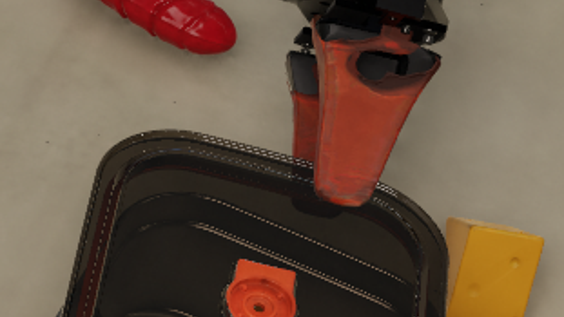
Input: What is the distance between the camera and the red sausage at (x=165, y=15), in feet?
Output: 4.8 feet
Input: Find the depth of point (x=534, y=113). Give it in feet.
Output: 5.0 feet
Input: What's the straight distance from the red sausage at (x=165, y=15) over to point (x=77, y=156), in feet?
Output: 0.3 feet
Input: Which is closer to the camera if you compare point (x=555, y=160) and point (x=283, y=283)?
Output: Point (x=283, y=283)
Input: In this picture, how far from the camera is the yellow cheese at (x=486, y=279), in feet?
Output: 4.5 feet
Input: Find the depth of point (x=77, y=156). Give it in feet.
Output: 4.6 feet
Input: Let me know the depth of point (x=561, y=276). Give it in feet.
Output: 4.7 feet
